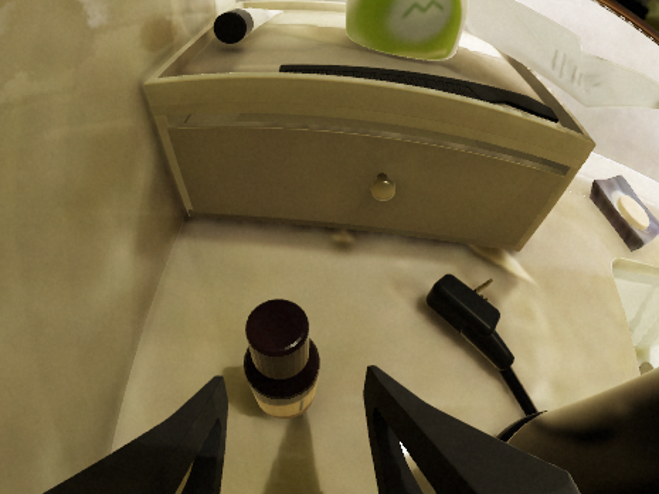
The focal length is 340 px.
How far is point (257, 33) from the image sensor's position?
22.0 cm

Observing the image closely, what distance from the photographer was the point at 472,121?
157 millimetres

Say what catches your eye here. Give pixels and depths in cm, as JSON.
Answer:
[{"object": "dark soap dish", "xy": [614, 188], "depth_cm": 29.7}, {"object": "small dark bottle", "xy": [282, 392], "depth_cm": 11.9}]

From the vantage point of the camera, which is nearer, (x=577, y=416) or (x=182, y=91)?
(x=577, y=416)

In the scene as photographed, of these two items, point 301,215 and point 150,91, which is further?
point 301,215

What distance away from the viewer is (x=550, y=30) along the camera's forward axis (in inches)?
5.38

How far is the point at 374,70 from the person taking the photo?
6.84 inches

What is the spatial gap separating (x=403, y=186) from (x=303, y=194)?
2.38 inches

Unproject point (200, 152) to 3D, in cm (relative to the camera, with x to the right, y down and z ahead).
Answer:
(-7.3, -5.6, 18.0)

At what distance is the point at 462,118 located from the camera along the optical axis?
6.16 inches

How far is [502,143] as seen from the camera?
0.541 feet

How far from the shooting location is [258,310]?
0.351ft

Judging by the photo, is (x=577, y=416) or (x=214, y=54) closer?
(x=577, y=416)

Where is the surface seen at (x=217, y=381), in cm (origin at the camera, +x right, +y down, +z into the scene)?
(-3.5, 4.2, 9.5)

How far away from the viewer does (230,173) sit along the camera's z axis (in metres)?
0.19

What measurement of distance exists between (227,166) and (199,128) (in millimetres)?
30

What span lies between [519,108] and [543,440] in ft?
0.60

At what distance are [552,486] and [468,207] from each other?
0.19m
